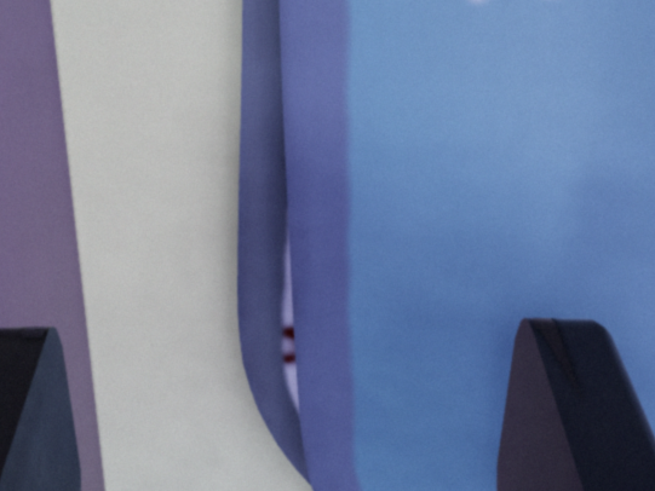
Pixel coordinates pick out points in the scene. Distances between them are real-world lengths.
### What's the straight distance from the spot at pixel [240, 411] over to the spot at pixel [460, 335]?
54 mm

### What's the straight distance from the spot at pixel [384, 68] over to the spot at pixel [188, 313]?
65 mm

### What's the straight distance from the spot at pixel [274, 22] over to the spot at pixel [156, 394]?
80 mm

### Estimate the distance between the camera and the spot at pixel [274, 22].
137 mm

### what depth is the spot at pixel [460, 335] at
144 mm

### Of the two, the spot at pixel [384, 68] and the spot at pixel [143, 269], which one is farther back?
the spot at pixel [143, 269]

